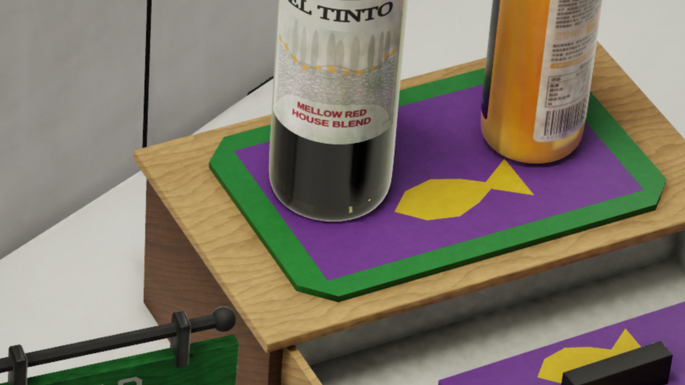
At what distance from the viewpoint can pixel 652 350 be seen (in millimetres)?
1543

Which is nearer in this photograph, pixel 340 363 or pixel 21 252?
pixel 340 363

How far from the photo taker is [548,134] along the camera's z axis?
1.586 metres

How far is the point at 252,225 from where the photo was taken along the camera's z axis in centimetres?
155.8

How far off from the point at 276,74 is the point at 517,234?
5.69 inches

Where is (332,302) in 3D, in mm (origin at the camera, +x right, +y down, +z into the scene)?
(-5, 52, 1521)

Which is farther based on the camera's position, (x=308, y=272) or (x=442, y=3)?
(x=442, y=3)

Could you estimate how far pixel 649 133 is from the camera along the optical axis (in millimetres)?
1634

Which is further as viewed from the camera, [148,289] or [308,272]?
[148,289]

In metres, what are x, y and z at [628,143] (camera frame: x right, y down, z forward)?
(0.145, -0.025, 1.621)

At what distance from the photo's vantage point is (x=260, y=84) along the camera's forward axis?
1808 mm

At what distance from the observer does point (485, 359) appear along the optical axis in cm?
157.0

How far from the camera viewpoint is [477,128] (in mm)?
1623

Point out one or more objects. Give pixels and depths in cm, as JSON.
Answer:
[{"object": "dark wine bottle", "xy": [348, 171], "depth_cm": 153.7}, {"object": "orange juice bottle", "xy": [526, 91], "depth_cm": 157.0}]

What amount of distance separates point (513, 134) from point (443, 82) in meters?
0.074

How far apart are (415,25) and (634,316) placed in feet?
1.057

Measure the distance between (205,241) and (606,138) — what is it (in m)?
0.219

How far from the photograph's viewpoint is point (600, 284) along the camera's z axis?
5.310 feet
